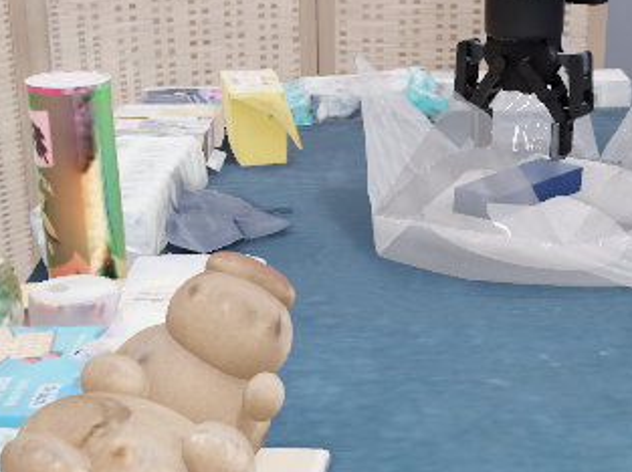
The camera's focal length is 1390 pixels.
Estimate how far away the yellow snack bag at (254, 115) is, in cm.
173.2
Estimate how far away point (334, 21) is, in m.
2.341
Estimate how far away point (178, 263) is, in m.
1.118
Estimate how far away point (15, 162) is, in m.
2.175
